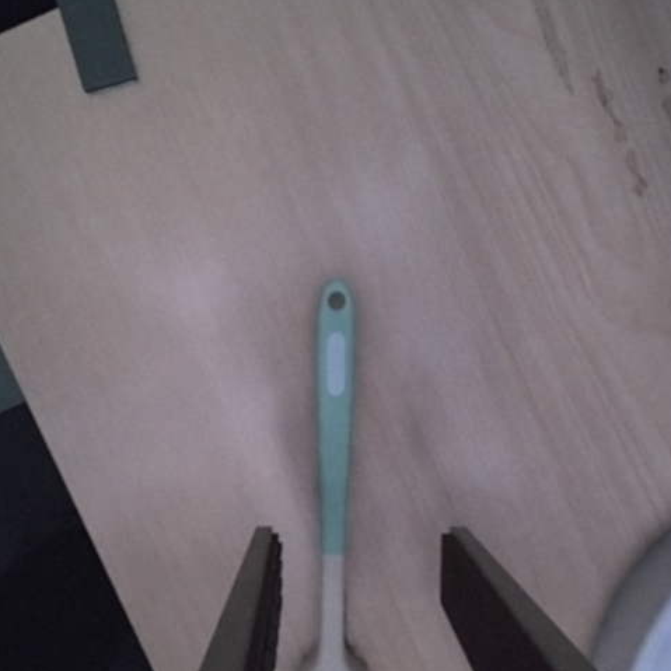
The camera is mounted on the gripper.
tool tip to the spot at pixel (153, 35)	199 millimeters
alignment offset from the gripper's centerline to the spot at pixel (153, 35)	left 76 millimeters / up 181 millimeters
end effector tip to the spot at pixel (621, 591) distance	128 millimeters
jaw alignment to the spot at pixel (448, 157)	right 41 millimeters / up 134 millimeters
